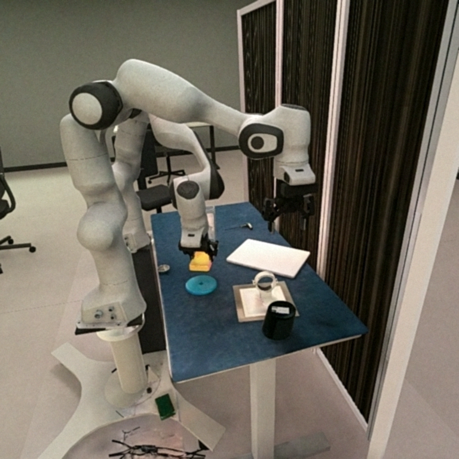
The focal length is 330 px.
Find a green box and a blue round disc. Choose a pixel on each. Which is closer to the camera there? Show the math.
Green box: at (163, 407), depth ≈ 145.2 cm
Blue round disc: at (209, 284), depth ≈ 122.7 cm
Depths: 122.7 < 145.2
Closer to the camera: blue round disc
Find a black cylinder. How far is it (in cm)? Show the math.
Position in the image: (277, 315)
Opposite edges: (274, 339), (283, 300)
Size in the image = √((283 - 274)² + (339 - 300)²) = 40 px
Physical size ≈ 11.7 cm
Depth = focal length × physical size / size in the image = 330 × 11.7 / 40 = 96.5 cm
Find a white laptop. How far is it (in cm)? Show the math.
Position in the image: (250, 253)
Opposite edges: (235, 250), (302, 265)
Size in the image = √((302 - 235)² + (265 - 250)²) = 69 px
Physical size ≈ 29.7 cm
Depth = focal length × physical size / size in the image = 330 × 29.7 / 69 = 142.0 cm
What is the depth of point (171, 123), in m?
1.107
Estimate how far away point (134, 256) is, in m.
1.523
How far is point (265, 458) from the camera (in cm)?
128.0
